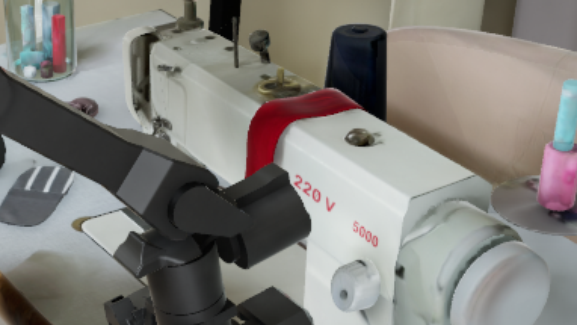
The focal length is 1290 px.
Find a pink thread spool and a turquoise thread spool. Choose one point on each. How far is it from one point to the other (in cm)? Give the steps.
Pink thread spool: at (549, 192), depth ~ 124.7 cm
Turquoise thread spool: at (565, 129), depth ~ 121.7 cm
Offset across the image ~ 5.8 cm
Depth offset = 124.7 - 121.7 = 3.0 cm
Total distance = sqrt(offset across the image**2 + depth offset**2) = sqrt(5.8**2 + 3.0**2) = 6.5 cm
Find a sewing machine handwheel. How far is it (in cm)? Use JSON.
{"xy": [488, 312], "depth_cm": 97.4}
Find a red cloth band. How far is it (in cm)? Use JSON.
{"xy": [263, 142], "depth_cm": 114.9}
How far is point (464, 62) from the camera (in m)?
1.76
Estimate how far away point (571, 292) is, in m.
1.34
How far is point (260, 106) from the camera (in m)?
1.16
